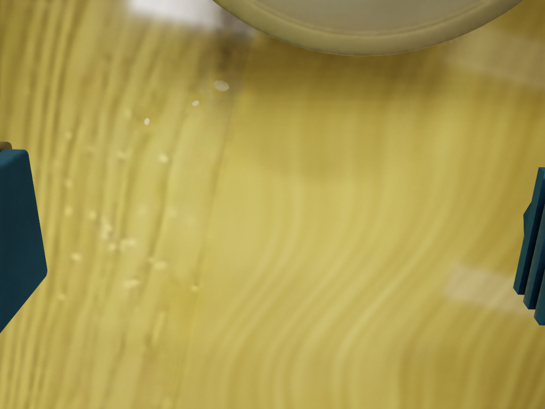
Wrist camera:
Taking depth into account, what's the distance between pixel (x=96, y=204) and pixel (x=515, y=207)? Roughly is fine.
Close to 7 inches.
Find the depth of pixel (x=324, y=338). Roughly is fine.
Its depth is about 10 inches.
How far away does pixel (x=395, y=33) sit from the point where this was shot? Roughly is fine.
4 inches or so.
